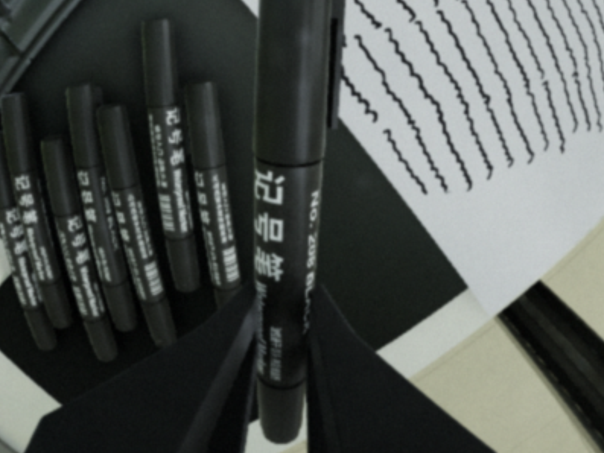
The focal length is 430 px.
How much approach distance remains between the fingertips and the white paper at column 540, row 88? Measure in mm.
Answer:
124 millimeters
In which lateral direction, left or right, does the white paper at column 540, row 88 sit relative to the gripper?
Answer:
Right
Where does the white paper at column 540, row 88 lie vertically with respect to the gripper's line of approach, according to the wrist camera? Measure in mm.
Answer:
Up by 35 millimeters
